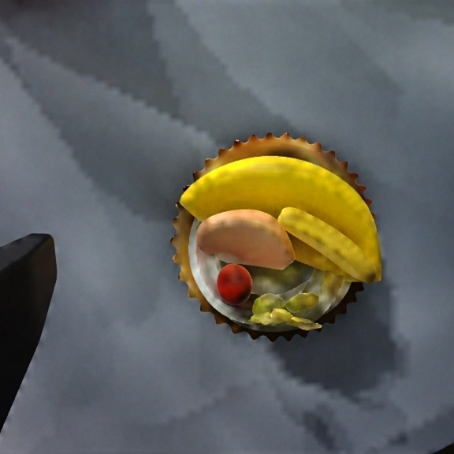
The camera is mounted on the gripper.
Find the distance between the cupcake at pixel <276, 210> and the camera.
Maybe 6.0 inches.

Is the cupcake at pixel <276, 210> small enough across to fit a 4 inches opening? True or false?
True.

